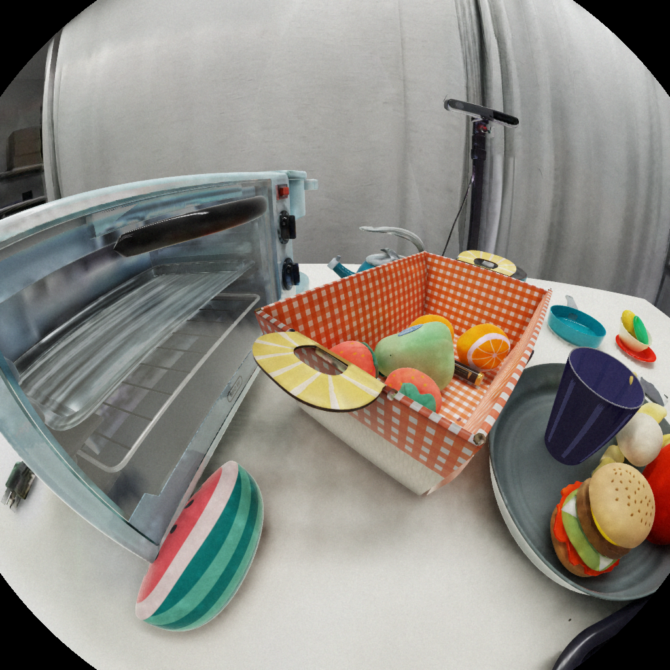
(1) How far into the scene is the teal frying pan located at (x=585, y=328), counting from the camera?
a) 22.7 cm
b) 37.0 cm
Solution: b)
(2) Ranking the purple cup located at (x=595, y=373) and the small cream bowl located at (x=634, y=348) by distance from the camera, which comes out farther?
a) the small cream bowl
b) the purple cup
Solution: a)
(3) Work out how far the toy burger located at (x=587, y=518) is from the camera's viewpoint.
a) 9.3 cm
b) 4.6 cm
c) 18.7 cm
d) 37.5 cm
Solution: a)
(4) In this picture, how far from the camera is the watermelon slice plushy located at (x=197, y=541)?
a) 7.2 cm
b) 10.3 cm
c) 5.1 cm
Solution: b)
(5) How big is the depth gap between point (x=447, y=118) and point (x=449, y=573)?
a) 40.3 cm
b) 62.8 cm
Solution: b)
(6) Between point (x=487, y=224) and point (x=414, y=102), which is nearer the lens?
a) point (x=487, y=224)
b) point (x=414, y=102)
Solution: b)
(7) Guess how far point (x=376, y=570) is from the lens.
a) 8.2 cm
b) 3.3 cm
c) 13.1 cm
d) 5.2 cm
Solution: c)
(8) Depth of point (x=427, y=606) from the viewer?
a) 10.5 cm
b) 5.7 cm
Solution: a)
